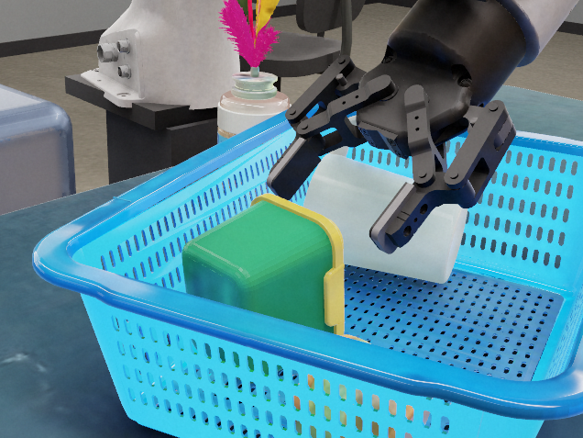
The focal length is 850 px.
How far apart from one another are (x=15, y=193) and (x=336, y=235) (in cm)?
53.2

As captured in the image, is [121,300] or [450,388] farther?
[121,300]

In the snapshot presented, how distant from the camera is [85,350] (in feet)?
1.710

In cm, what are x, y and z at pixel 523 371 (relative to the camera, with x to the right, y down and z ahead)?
(13.9, 9.1, 51.1)

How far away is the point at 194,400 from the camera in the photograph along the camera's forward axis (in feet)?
1.351

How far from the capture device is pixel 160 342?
39.8 centimetres

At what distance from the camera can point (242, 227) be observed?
48.4 cm

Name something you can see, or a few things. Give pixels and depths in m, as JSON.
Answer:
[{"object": "blue basket", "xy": [510, 412], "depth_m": 0.306}]

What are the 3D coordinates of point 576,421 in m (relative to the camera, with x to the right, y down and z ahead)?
(0.159, 0.113, 0.478)

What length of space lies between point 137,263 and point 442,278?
0.228 m

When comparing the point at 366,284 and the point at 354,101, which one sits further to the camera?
the point at 366,284

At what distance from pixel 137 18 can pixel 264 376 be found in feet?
2.270

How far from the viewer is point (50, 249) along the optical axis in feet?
1.335

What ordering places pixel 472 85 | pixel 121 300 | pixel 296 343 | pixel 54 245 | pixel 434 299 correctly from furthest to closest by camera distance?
pixel 434 299 → pixel 472 85 → pixel 54 245 → pixel 121 300 → pixel 296 343

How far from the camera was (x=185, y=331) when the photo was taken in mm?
385

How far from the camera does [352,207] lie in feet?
1.938

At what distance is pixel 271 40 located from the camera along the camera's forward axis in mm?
725

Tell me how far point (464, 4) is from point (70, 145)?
56.0cm
